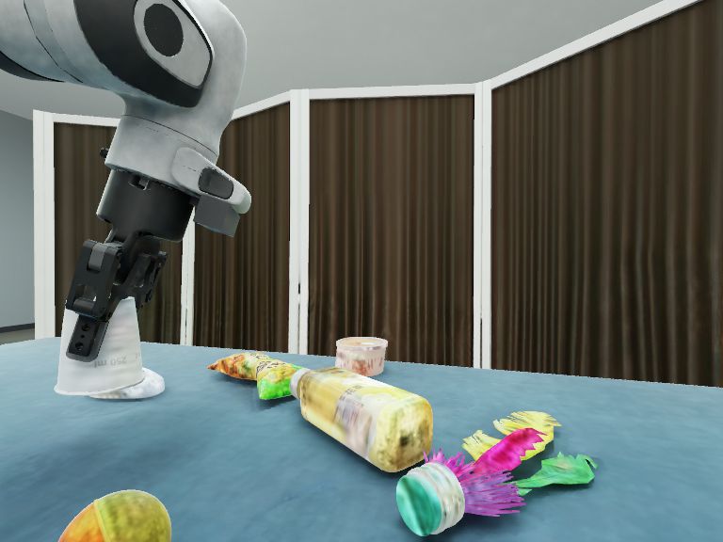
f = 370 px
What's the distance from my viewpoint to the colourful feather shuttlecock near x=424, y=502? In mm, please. 234 mm.
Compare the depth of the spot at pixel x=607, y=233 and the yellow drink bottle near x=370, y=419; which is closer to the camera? The yellow drink bottle near x=370, y=419.
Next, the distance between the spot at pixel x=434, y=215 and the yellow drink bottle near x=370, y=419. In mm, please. 875 mm.
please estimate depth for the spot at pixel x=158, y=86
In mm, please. 283 mm.
